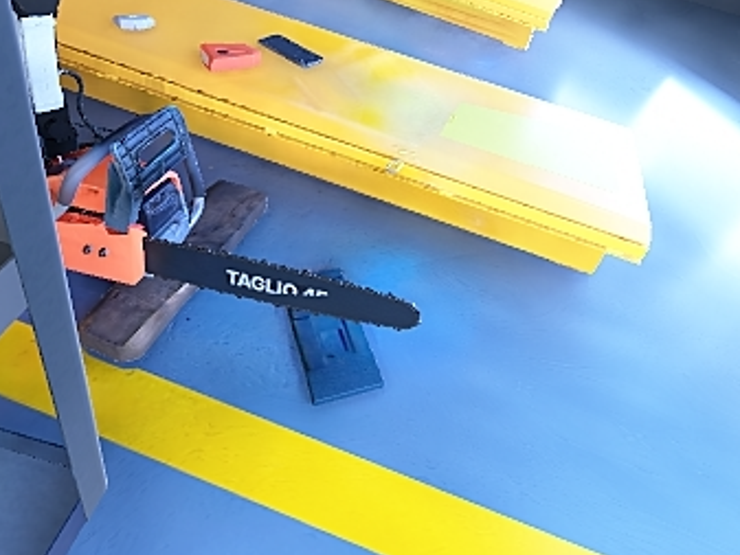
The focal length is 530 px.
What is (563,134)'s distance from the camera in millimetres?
1254

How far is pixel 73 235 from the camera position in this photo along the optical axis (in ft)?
2.922

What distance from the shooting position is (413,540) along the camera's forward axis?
829mm

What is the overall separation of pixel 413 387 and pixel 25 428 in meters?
0.562

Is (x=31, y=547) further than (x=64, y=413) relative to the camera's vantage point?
Yes

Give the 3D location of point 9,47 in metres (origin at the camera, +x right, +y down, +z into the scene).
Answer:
(-0.214, -0.143, 0.310)

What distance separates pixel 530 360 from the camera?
1048mm

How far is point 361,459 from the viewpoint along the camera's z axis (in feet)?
2.903

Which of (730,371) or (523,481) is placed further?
(730,371)

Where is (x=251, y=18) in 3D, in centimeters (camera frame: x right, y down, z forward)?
(-32.8, -73.9, 137.7)

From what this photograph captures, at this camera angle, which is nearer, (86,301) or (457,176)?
(86,301)

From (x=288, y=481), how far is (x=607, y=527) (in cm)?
47.5

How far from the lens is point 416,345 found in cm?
102.7

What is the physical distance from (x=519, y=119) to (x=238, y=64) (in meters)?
0.699

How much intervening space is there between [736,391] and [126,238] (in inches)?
45.67

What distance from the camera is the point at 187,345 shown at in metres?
0.953

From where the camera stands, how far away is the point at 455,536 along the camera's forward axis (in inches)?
33.12

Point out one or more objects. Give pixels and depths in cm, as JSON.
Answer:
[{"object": "brown wooden block", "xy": [110, 327], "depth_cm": 90.3}, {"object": "orange chainsaw", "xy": [154, 229], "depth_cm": 90.2}, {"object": "long yellow platform", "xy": [567, 156], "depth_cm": 118.8}]
